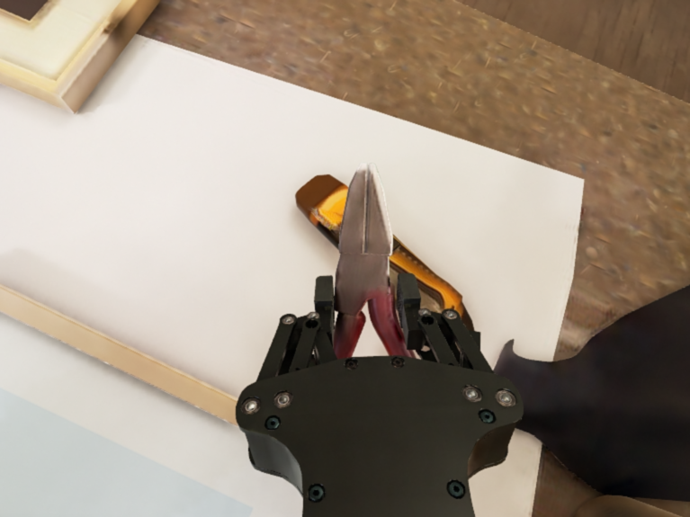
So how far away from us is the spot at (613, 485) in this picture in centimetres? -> approximately 24.9 cm
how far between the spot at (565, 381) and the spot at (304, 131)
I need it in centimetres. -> approximately 25.9 cm
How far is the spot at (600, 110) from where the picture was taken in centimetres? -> approximately 34.7 cm
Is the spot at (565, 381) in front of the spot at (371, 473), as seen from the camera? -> no
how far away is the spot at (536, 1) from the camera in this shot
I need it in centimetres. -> approximately 142.0 cm
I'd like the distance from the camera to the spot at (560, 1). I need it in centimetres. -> approximately 143.6 cm
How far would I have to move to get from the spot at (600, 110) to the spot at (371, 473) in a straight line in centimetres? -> approximately 38.0 cm
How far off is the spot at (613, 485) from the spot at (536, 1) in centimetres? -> approximately 168.5 cm
